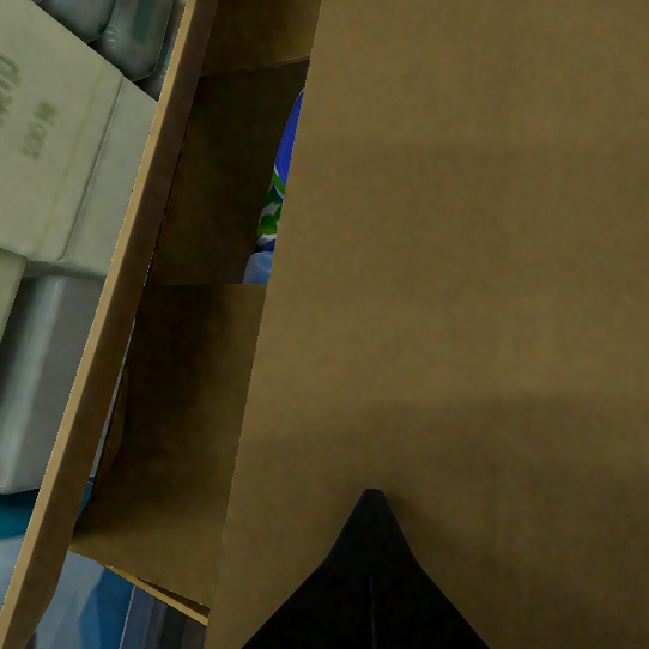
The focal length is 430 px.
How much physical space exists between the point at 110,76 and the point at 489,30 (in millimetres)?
310

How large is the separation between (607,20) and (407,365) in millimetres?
138

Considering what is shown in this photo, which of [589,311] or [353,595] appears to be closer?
[353,595]

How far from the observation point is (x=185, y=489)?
8.26 inches

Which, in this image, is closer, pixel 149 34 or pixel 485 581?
pixel 485 581

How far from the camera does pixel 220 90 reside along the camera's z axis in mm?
279

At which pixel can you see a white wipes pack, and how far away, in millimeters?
(77,14), 312 millimeters

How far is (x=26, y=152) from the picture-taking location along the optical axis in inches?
11.68

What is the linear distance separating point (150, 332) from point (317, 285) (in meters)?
0.145

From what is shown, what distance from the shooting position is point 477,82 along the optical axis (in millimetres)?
134

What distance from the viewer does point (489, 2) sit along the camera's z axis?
13.8 cm

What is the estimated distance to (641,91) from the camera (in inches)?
5.01

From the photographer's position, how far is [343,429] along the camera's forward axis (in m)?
0.115

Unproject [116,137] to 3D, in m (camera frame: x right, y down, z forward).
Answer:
(-0.160, -0.148, 0.348)

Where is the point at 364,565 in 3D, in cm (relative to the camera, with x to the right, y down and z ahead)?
(0.7, 3.8, 7.0)

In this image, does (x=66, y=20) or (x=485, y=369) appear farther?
(x=66, y=20)

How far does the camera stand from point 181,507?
206 millimetres

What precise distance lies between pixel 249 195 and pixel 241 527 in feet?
0.805
